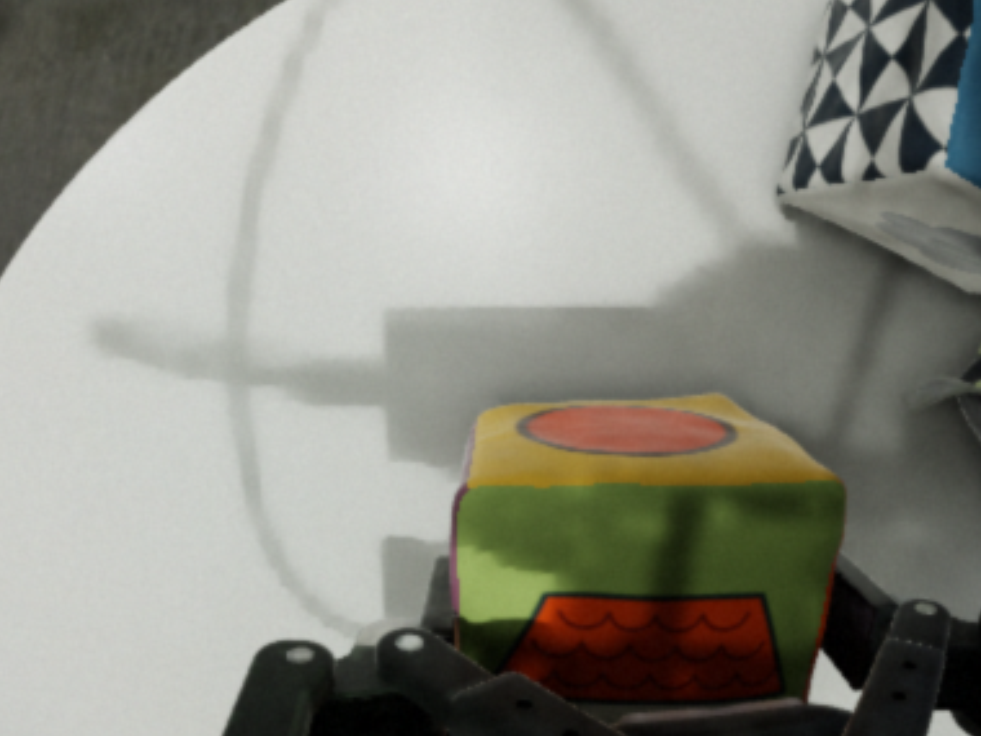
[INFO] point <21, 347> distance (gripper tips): 21.2 centimeters
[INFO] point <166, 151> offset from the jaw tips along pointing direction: 3.6 centimeters
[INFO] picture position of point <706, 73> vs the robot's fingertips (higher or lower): higher
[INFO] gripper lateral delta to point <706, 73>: right: 2.7 centimeters
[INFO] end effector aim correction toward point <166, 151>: left: 13.8 centimeters, up: 11.4 centimeters
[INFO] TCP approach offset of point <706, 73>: 3.4 centimeters
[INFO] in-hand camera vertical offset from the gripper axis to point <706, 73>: up: 13.4 centimeters
